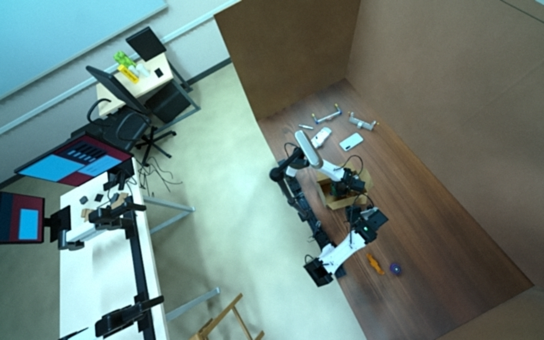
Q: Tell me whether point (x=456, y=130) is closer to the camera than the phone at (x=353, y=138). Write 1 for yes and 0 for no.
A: 1
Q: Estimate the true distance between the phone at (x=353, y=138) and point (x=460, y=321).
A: 1.079m.
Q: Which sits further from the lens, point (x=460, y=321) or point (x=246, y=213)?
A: Point (x=246, y=213).
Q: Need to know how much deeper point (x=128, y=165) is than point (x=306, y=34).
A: 0.529m.
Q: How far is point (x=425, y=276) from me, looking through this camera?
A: 0.987m.
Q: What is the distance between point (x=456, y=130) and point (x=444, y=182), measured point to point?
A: 0.357m.
